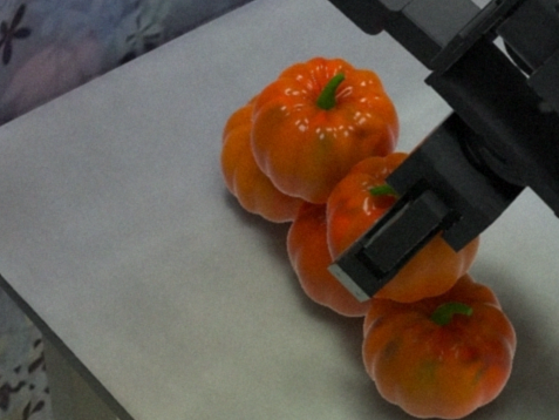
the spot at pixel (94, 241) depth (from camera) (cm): 119
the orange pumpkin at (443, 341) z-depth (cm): 106
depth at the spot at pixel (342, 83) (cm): 112
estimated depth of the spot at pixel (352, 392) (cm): 111
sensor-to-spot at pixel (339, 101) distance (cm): 111
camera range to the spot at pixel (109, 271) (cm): 117
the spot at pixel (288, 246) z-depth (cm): 114
